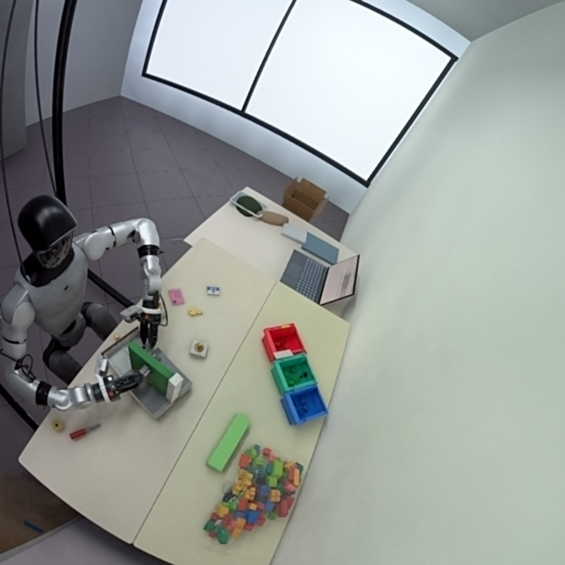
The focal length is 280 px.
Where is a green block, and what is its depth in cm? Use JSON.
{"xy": [227, 438], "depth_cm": 71.8}
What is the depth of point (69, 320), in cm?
68.3
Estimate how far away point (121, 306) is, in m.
1.605
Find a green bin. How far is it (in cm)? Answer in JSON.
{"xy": [298, 361], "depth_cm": 97.7}
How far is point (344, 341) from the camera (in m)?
1.179
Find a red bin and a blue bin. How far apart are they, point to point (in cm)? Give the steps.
Red bin: at (298, 347), depth ≈ 105.6 cm
Blue bin: at (320, 407), depth ≈ 93.2 cm
Difference in the image plane ≈ 20.8 cm
Depth difference = 105.6 − 93.2 = 12.4 cm
Straight-line distance = √(difference in the image plane² + depth difference²) = √(20.8² + 12.4²) = 24.2 cm
